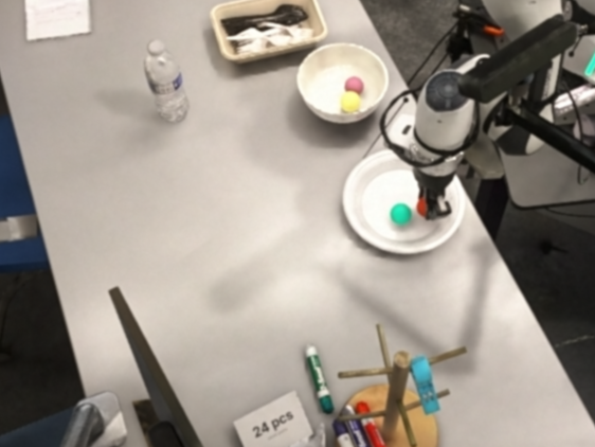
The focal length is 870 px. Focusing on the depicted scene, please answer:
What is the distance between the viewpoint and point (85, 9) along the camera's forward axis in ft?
6.221

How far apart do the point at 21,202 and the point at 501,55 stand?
1324 millimetres

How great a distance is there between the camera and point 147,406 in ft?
4.772

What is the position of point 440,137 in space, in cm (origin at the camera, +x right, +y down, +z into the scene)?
(21.8, -13.1, 130.8)

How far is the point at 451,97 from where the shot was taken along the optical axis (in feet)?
4.155

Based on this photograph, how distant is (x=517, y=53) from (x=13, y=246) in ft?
4.318

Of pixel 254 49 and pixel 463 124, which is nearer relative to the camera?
pixel 463 124

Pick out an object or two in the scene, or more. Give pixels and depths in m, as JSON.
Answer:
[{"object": "small white box", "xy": [268, 446], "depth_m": 1.384}, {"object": "white folded paper", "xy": [55, 4], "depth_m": 1.906}, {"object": "beige tray", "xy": [219, 12], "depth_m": 1.835}]

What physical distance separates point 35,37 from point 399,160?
0.816m

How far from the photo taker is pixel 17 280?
2044 mm

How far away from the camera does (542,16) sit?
1.150m

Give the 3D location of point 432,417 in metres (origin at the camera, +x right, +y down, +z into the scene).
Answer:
(0.221, 0.317, 1.411)

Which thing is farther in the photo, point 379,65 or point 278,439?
point 379,65

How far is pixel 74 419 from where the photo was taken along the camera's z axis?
4.383 ft

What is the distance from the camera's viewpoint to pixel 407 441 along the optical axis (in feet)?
4.574

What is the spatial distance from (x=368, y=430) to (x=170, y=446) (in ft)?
1.651

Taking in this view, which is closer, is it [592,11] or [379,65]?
[592,11]

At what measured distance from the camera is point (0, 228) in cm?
171.0
